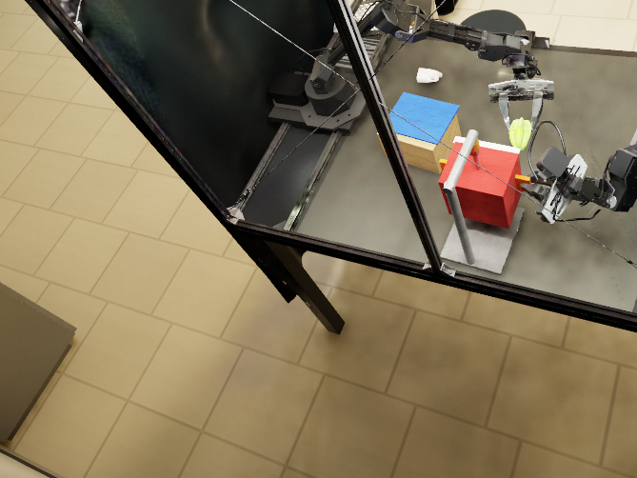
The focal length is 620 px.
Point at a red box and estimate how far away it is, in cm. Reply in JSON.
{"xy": [463, 184], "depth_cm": 130.8}
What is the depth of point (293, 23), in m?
1.819
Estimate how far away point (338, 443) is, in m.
2.015
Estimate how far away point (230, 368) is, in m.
2.261
